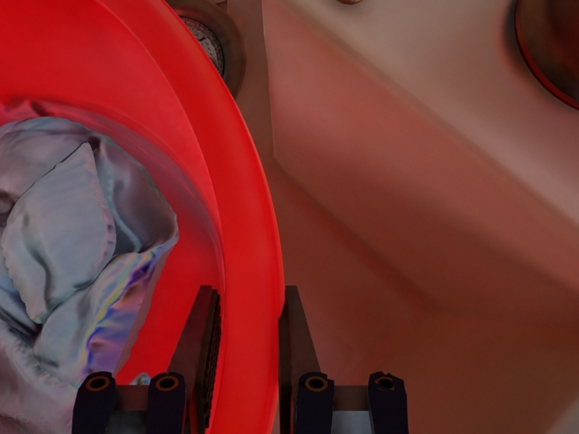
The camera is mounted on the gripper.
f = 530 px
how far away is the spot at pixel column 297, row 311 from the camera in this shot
I'd say 18.3cm.
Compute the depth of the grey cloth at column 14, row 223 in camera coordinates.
Close to 31.0cm.
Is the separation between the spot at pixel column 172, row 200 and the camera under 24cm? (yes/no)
No
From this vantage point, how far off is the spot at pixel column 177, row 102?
That's 21.6cm.
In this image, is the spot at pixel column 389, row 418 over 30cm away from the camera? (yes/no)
No
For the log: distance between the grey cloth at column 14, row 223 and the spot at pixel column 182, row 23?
Approximately 17.9cm.
